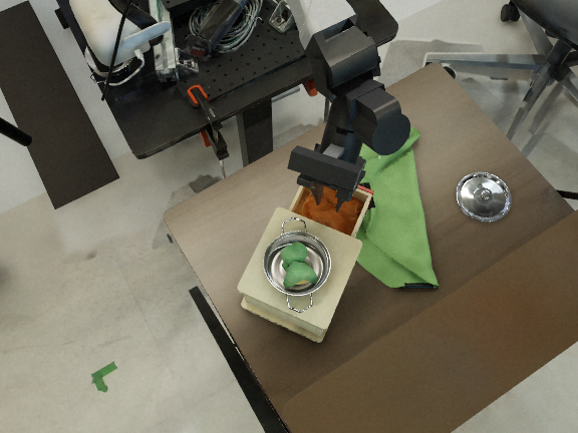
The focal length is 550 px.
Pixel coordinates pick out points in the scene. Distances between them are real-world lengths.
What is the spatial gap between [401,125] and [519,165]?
0.45 metres

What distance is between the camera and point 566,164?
6.013 feet

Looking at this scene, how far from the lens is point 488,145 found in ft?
3.42

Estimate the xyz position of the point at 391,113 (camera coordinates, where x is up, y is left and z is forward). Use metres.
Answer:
(0.124, -0.124, 0.666)

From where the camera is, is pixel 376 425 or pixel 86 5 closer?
pixel 376 425

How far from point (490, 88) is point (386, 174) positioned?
3.739ft

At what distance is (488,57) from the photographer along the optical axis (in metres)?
1.82

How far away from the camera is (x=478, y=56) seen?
6.026ft

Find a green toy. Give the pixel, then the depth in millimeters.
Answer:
(299, 253), 804 millimeters

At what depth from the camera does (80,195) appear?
1770 mm

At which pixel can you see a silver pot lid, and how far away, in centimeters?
(484, 188), 100.3 centimeters

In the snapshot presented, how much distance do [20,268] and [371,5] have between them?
128.9 centimetres

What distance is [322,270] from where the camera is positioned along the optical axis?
0.83 metres

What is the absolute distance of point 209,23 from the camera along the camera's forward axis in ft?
3.44

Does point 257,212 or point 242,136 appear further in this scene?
point 242,136

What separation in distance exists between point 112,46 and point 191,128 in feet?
0.66

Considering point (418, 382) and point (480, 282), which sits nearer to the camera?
point (418, 382)

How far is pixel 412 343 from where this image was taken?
0.77 metres

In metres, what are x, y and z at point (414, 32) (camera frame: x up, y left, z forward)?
(0.682, -0.466, 2.050)
